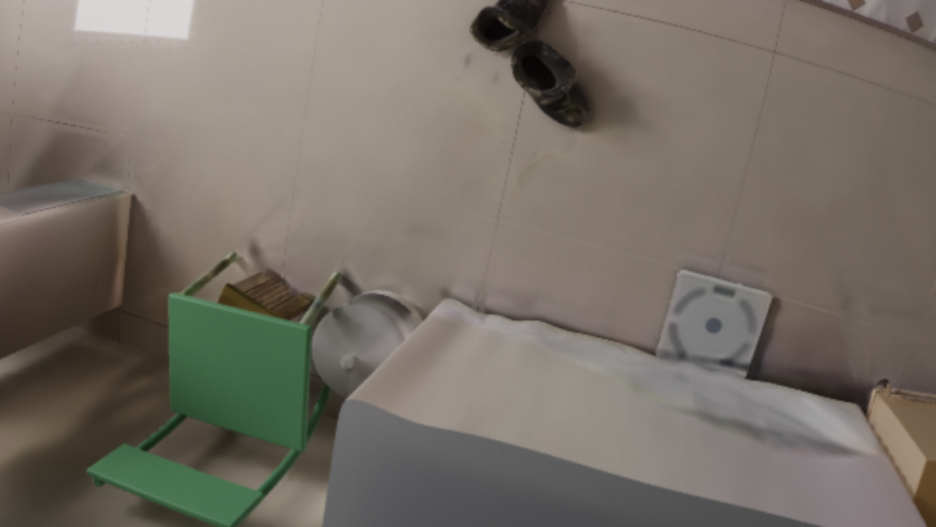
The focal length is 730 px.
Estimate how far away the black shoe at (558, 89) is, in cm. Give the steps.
Real span ≈ 25.0 cm
Opposite edges: (520, 45), (586, 121)
Apparent span = √((586 − 520)² + (121 − 45)²) = 101 px
Distance = focal length × real span / apparent span = 730 × 25.0 / 101 = 180.7 cm
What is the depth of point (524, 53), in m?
1.73
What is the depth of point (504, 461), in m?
1.28
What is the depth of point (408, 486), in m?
1.35
